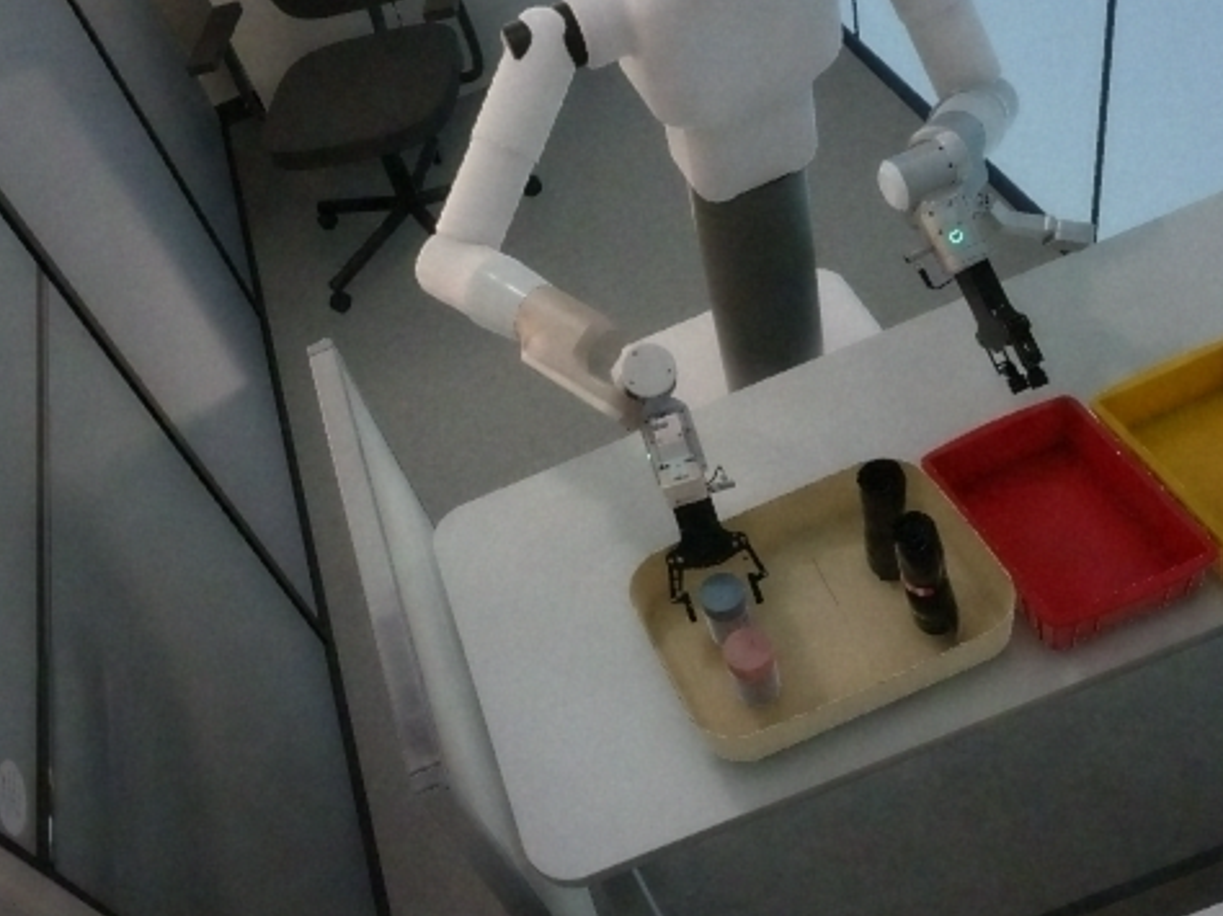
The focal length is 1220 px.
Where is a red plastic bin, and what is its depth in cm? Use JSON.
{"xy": [1110, 519], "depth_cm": 130.0}
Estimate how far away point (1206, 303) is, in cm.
144.9
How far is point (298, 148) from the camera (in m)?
2.82
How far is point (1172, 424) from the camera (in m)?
1.35
